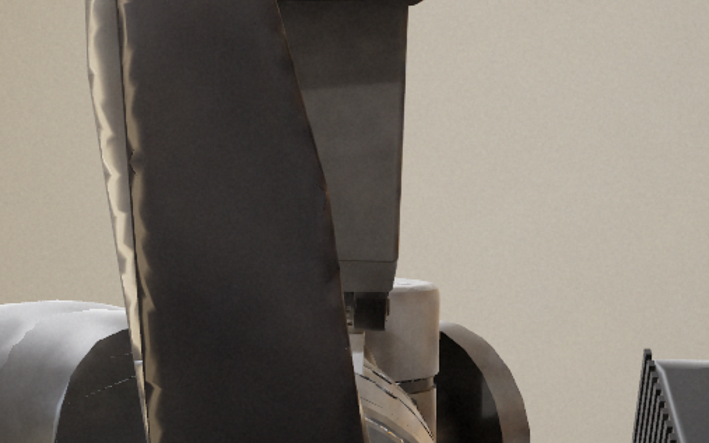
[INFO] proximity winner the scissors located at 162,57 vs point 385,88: the scissors located at 162,57
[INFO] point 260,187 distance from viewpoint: 11.3 cm
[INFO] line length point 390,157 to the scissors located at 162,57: 17.5 cm
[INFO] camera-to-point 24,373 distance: 42.0 cm
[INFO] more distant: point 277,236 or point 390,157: point 390,157
